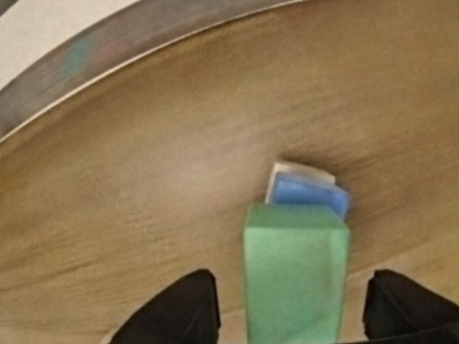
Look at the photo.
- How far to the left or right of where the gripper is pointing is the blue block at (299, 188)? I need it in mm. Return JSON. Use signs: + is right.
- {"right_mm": 3}
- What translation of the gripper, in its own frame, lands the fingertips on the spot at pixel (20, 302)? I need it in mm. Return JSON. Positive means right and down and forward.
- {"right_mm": -241, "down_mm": 87, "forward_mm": 73}
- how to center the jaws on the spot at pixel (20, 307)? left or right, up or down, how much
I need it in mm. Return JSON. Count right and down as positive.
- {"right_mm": -244, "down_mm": 94}
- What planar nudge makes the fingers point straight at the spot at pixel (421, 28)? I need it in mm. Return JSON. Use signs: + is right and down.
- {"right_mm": 91, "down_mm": -129}
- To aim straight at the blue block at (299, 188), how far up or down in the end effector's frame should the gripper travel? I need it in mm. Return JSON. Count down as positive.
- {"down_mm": -36}
